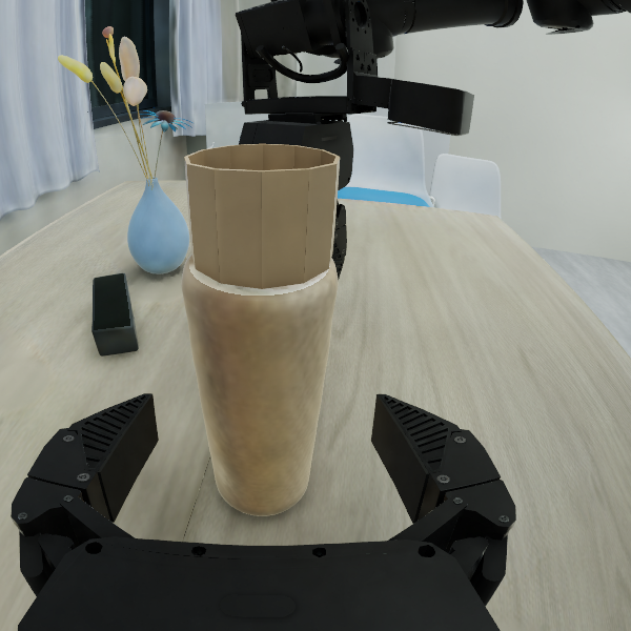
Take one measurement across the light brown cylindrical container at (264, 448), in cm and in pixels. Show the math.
True size ≈ 5.7 cm
Edge pixels: (188, 329), (331, 330)
Apparent size = √((331 - 188)² + (330 - 329)²) = 143 px
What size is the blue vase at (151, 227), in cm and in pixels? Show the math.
True size ≈ 9.8 cm
Edge pixels: (136, 205), (178, 266)
Apparent size = √((178 - 136)² + (266 - 205)²) = 74 px
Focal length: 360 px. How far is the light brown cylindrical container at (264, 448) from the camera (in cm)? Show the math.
Distance from the camera = focal length · true size / apparent size = 360 · 5.7 / 143 = 14.3 cm
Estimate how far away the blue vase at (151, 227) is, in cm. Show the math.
Distance from the camera = focal length · true size / apparent size = 360 · 9.8 / 74 = 47.7 cm
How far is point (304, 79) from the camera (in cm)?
24.7
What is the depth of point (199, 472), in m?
0.23
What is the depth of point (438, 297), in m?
0.44
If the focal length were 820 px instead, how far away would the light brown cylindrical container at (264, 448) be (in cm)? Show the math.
Distance from the camera = focal length · true size / apparent size = 820 · 5.7 / 143 = 32.7 cm
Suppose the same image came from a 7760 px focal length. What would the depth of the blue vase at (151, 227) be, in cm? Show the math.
Distance from the camera = focal length · true size / apparent size = 7760 · 9.8 / 74 = 1027.7 cm
